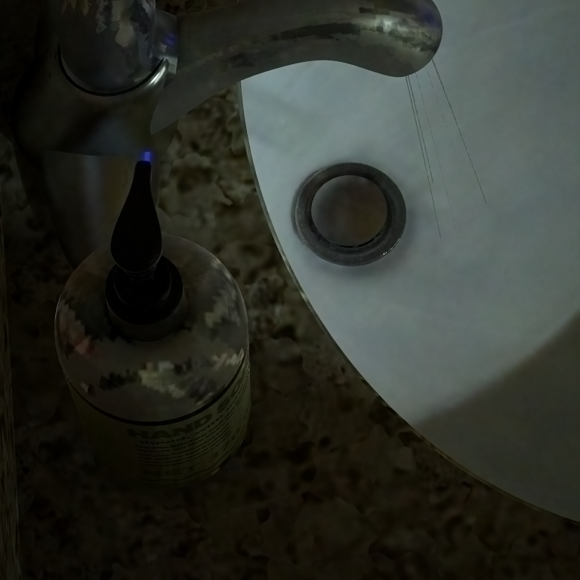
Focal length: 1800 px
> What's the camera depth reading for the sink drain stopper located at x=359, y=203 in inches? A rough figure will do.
36
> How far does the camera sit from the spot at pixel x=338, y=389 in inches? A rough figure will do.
29
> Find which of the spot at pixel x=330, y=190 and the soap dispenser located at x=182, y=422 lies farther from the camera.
spot at pixel x=330, y=190
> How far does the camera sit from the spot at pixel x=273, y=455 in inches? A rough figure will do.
28
